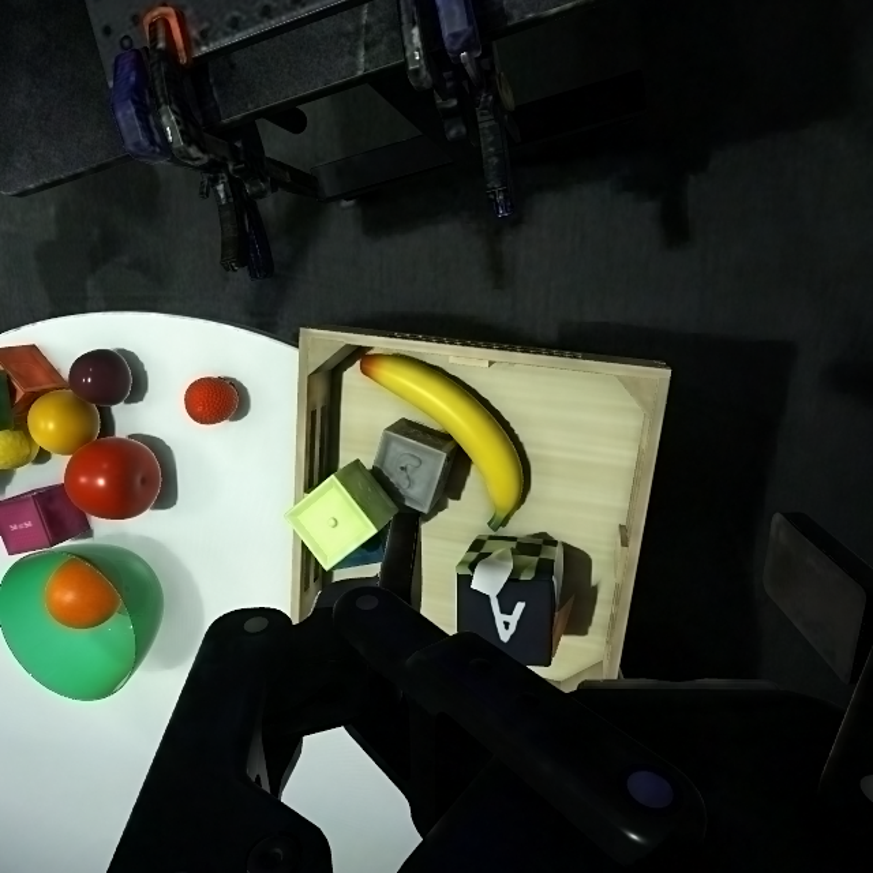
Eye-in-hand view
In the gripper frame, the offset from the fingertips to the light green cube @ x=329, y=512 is 12.4 centimetres left, 12.5 centimetres down and 27.1 centimetres forward.
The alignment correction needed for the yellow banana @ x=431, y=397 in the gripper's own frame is 5.0 centimetres left and 5.4 centimetres down.
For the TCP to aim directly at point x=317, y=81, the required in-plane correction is 13.3 centimetres left and 17.5 centimetres up.
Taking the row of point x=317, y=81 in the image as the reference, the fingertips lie below it.
